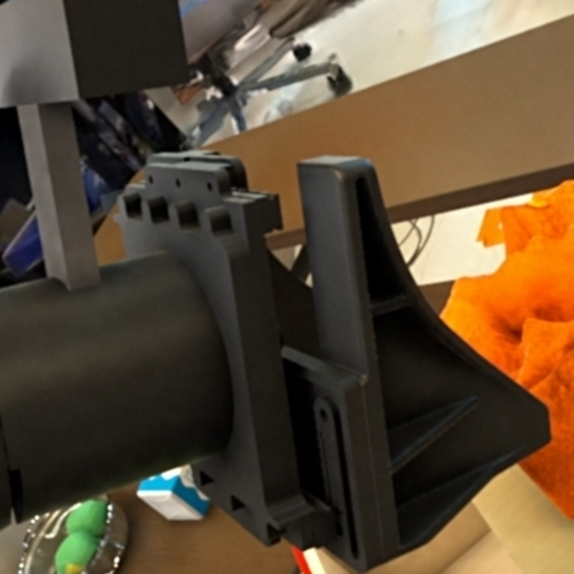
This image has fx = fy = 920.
distance camera point [503, 44]
24.3 in.
What's the additional depth of point [489, 376] compared with point [43, 390]?
2.2 in.
Figure out whether point [489, 572] or point [70, 175] is nearer the camera.
Point [70, 175].
Tell me how far into the scene point [437, 565] sits, measured from the camera.
20.4 in.
What's the z-distance of point [447, 376] from the camera?
10.1 in.
Report the point-to-point distance between point [503, 44] and point [43, 390].
19.4 in.
Please give distance of point [437, 565] from point [489, 572].
1.1 in.
